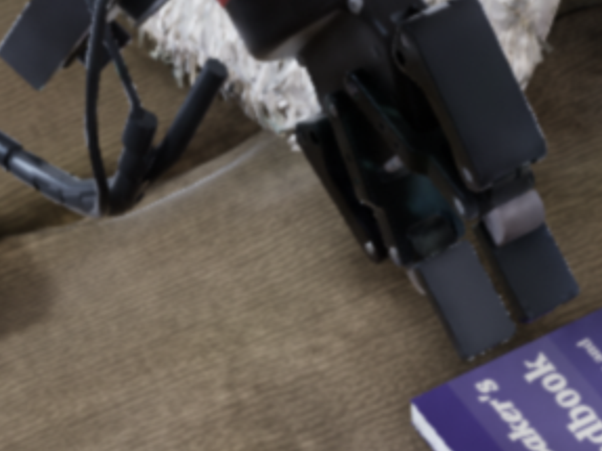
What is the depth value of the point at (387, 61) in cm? 104.1cm
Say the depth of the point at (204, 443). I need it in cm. 108.2cm
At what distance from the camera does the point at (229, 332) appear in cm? 112.6cm
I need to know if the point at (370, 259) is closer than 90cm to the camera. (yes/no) no
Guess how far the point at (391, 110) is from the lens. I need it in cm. 104.8cm
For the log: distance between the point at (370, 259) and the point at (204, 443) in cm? 9.4cm
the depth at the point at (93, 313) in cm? 114.9cm
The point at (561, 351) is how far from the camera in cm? 109.2cm
